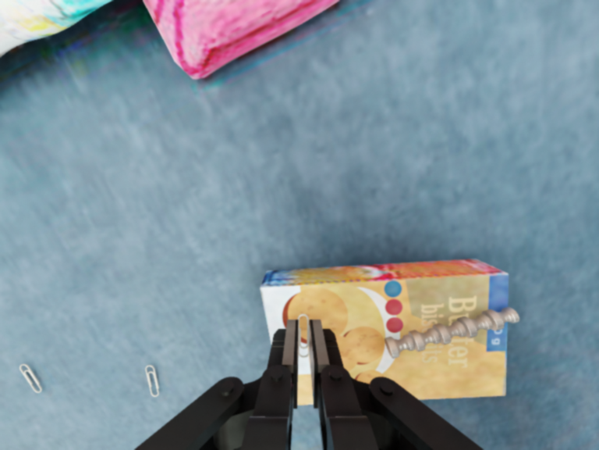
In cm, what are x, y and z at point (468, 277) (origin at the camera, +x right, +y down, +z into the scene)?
(10.8, 3.4, 14.0)

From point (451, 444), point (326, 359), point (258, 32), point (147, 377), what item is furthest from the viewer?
point (147, 377)

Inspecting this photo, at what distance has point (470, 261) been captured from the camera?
16.1cm

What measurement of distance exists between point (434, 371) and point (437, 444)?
10.7 cm

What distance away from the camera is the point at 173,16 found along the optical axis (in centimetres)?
12.2

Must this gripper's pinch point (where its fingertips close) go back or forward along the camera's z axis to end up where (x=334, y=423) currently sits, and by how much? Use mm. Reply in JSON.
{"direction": "back", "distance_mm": 61}

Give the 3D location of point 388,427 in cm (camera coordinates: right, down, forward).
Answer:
(3.2, 7.2, 7.7)

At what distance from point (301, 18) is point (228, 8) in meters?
0.04

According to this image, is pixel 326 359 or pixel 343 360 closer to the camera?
pixel 326 359

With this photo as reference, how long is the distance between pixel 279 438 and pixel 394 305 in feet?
0.35

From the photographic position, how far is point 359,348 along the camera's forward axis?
0.15 metres

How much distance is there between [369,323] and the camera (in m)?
0.14

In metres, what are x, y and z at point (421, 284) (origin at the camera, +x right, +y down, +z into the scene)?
(0.079, 0.038, 0.141)

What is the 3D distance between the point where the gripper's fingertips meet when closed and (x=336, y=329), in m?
0.03

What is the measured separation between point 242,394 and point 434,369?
13.8cm

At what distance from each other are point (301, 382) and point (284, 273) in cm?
7.5

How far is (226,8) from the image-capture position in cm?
12.2

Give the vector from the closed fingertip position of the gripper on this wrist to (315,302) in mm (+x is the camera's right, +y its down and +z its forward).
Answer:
(8, -16, 17)

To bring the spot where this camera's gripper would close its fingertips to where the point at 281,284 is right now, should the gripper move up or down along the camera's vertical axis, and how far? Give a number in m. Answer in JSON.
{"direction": "up", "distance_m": 0.028}

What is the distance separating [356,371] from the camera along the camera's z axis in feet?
0.49

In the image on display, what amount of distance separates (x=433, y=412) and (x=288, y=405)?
0.05 metres

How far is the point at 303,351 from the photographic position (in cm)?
14.9

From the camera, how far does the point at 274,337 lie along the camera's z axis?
11.9 centimetres

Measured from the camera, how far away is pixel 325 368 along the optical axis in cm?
9.2

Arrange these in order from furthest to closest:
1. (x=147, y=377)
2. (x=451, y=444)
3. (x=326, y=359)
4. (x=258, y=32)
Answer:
(x=147, y=377), (x=258, y=32), (x=326, y=359), (x=451, y=444)

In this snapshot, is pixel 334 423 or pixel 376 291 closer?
pixel 334 423

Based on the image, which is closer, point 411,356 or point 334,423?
point 334,423
